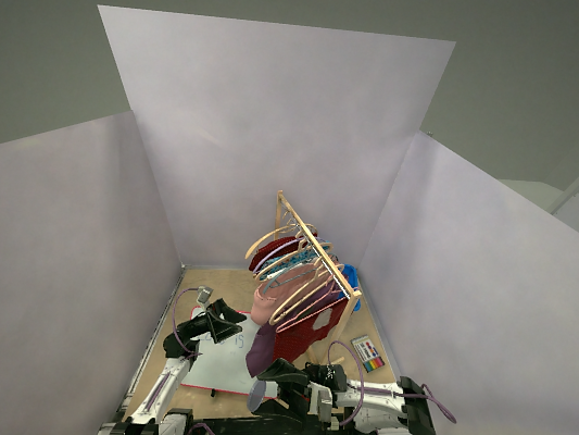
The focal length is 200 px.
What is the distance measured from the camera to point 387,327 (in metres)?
1.088

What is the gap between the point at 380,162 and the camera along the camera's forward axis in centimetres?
99.7

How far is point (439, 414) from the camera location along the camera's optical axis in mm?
748

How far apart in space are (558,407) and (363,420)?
1.537 ft

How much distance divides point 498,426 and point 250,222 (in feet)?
3.727

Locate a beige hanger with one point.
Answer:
[279, 309]

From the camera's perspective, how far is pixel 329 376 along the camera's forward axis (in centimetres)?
53.7

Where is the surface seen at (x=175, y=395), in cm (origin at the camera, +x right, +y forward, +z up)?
(-45.7, 81.4, -71.0)

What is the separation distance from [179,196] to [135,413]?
83.2 cm

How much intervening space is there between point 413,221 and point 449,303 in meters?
0.347

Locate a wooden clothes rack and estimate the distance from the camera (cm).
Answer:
(344, 314), 61.8 cm

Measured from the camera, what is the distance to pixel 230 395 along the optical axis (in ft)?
2.724

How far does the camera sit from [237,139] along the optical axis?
89.8cm

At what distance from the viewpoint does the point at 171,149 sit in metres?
0.907

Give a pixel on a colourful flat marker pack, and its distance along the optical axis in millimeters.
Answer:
[364,347], 1012 millimeters

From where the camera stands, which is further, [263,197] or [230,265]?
[230,265]

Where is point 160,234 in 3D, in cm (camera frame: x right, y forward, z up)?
(-67.1, 105.4, -8.7)

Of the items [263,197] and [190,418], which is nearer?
[190,418]

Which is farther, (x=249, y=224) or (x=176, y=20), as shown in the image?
(x=249, y=224)

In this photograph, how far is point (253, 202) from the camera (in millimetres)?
1093
